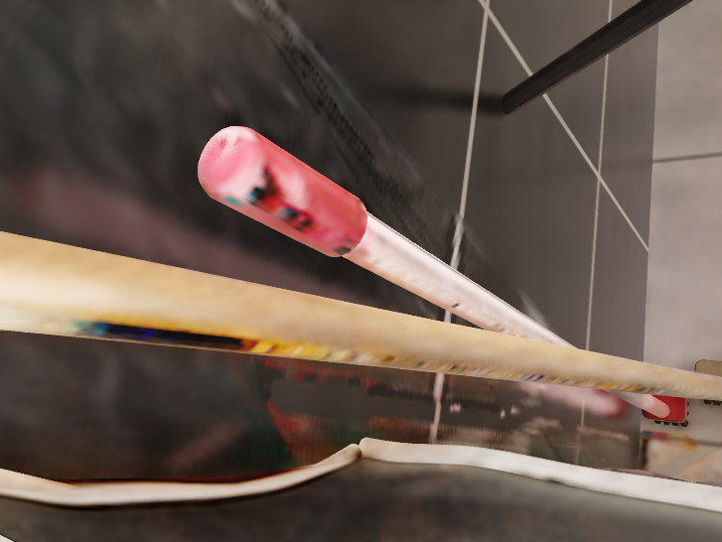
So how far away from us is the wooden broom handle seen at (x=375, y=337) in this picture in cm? 23.3
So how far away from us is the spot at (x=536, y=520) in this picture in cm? 19.4
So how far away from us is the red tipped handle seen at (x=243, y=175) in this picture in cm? 19.6
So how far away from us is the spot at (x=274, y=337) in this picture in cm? 19.9
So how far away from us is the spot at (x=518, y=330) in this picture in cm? 39.9
